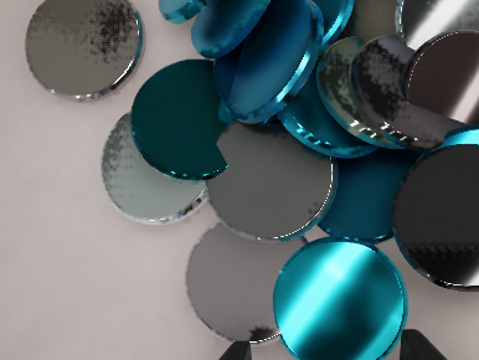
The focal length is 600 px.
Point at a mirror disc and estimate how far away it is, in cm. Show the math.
Location: (334, 308)
Edges: (273, 291), (406, 322)
Apparent size = sqrt((406 - 273)**2 + (322 - 291)**2) = 137 px
Real size ~ 2.7 cm
Distance from the camera = focal length * real size / apparent size = 600 * 2.7 / 137 = 11.8 cm
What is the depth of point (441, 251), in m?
0.109
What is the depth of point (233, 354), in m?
0.103
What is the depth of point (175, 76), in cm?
12.7
